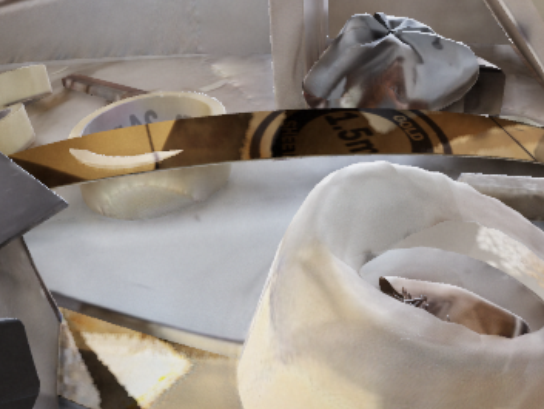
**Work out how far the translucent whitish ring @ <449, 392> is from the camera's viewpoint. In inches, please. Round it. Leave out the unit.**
6

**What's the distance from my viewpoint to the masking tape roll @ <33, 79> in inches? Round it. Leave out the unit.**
16

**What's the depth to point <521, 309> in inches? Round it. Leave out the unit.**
9

